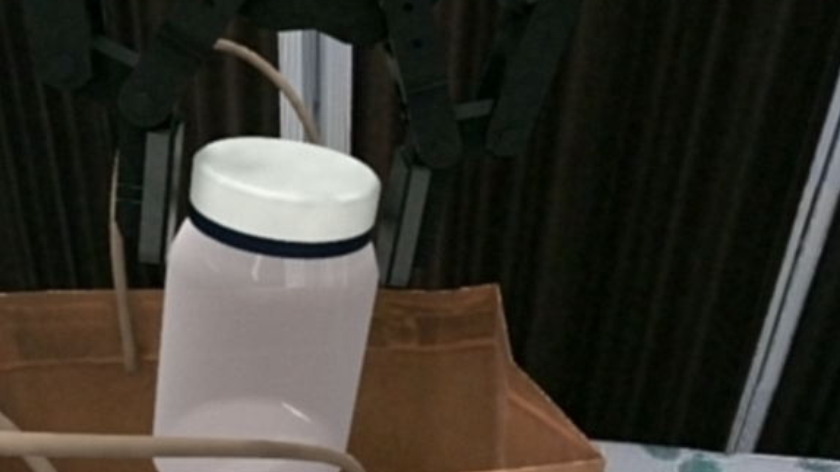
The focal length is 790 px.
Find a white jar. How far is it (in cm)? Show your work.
Pixel: (253, 328)
Endpoints: (164, 313), (365, 347)
Size in the image = √((365 − 164)² + (347 − 313)²) = 204 px
Real size ≈ 5.7 cm
Depth = focal length × real size ÷ size in the image = 790 × 5.7 ÷ 204 = 22.1 cm
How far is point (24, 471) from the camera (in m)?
0.30
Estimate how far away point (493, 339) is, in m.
0.31
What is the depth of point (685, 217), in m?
0.82
